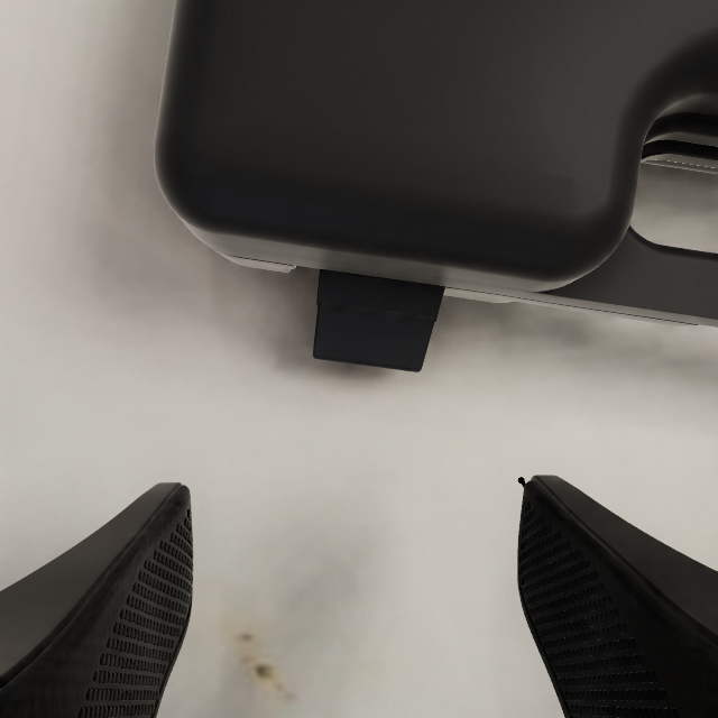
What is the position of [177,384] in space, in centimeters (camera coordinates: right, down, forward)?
(-4.4, 0.6, 16.7)

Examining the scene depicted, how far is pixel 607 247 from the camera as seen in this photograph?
0.383ft

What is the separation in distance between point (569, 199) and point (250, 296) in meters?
0.084

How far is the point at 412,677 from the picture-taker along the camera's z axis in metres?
0.167

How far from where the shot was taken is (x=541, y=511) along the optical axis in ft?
0.357

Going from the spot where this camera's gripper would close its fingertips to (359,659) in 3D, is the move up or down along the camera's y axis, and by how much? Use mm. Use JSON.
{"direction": "down", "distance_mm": 44}

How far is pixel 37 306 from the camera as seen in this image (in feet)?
0.547

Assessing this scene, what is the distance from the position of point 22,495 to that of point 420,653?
0.104m

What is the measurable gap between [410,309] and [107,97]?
9.4 cm

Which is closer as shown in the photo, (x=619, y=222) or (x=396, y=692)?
(x=619, y=222)

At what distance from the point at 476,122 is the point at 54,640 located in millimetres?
93

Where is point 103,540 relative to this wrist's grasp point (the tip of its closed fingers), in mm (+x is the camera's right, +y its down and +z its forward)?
(-34, -5, -30)

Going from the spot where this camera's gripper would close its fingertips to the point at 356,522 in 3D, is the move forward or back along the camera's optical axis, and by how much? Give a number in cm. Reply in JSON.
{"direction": "forward", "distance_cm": 4.6}

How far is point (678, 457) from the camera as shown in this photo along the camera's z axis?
0.559 feet

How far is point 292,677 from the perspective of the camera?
166 mm

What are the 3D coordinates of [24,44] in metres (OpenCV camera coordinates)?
(-0.082, -0.077, 0.168)

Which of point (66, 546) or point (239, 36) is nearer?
point (239, 36)

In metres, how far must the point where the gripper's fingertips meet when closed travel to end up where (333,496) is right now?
0.046

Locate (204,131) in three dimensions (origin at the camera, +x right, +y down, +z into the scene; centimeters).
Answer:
(-2.5, -3.6, 11.0)

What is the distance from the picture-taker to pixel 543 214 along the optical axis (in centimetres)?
11.2

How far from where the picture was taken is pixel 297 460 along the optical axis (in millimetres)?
168

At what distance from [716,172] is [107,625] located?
16.0cm

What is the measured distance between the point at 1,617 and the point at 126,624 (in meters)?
0.018

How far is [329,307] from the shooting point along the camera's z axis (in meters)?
0.143

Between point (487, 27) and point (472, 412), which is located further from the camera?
point (472, 412)
